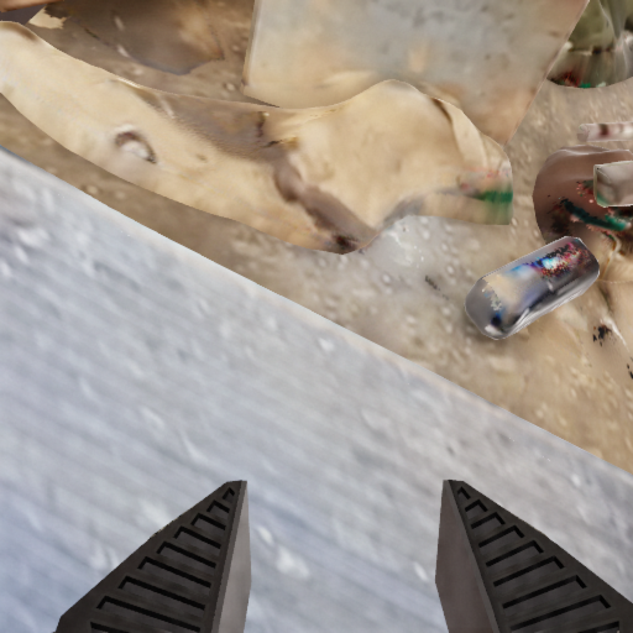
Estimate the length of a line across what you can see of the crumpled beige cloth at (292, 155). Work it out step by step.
True span: about 33.7 cm
Opposite edges: (22, 114), (512, 189)
Apparent span = sqrt((512 - 22)^2 + (189 - 114)^2) = 496 px
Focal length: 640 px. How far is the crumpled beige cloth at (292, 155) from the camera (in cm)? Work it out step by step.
Distance from the camera = focal length * true span / apparent span = 640 * 33.7 / 496 = 43.5 cm
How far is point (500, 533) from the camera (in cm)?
12.1
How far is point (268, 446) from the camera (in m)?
0.27
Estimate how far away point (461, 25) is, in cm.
42.7
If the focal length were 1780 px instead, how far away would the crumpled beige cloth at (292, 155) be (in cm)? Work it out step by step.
Distance from the camera = focal length * true span / apparent span = 1780 * 33.7 / 496 = 120.9 cm
